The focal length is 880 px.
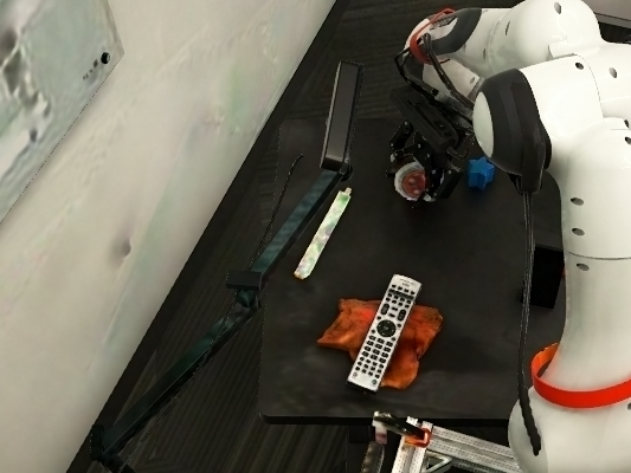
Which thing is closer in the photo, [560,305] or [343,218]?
[560,305]

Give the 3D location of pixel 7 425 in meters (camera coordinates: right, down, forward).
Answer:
(-0.619, 0.380, 1.757)

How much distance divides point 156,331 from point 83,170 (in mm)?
680

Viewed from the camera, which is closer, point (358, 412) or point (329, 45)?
point (358, 412)

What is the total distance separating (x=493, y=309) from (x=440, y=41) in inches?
18.44

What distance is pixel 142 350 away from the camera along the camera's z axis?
2.26 meters

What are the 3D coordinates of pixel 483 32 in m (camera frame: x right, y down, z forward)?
(0.202, -0.245, 1.063)

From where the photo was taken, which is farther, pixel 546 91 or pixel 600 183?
pixel 546 91

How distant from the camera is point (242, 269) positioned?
2474mm

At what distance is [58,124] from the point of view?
155.6cm

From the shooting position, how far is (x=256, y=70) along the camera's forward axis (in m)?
2.45

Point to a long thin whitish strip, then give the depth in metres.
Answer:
[332, 218], 1.521 metres

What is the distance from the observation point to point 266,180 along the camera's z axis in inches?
104.20

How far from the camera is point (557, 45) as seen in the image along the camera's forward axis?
923 millimetres

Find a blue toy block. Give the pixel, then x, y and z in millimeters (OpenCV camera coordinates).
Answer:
(478, 174), at (280, -106, 1516)

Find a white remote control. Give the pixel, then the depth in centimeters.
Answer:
[381, 354], 132.8 centimeters

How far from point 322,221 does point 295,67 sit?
4.316ft

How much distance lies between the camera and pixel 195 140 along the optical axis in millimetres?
2207

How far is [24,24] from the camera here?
4.553 feet

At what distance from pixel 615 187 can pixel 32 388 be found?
1367 millimetres
